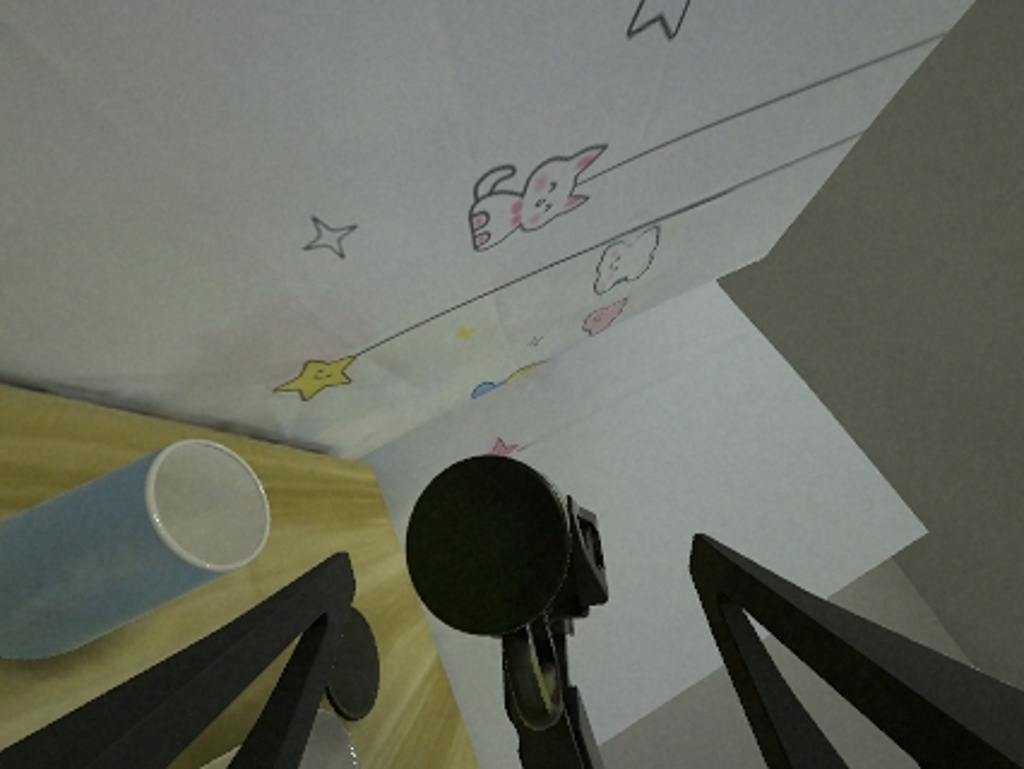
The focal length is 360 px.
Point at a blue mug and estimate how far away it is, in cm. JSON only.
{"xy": [37, 585], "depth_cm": 16.2}
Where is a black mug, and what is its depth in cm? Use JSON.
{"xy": [510, 537], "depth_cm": 16.9}
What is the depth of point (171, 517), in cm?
23.7
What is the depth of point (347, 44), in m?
0.171
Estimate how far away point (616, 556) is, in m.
0.675
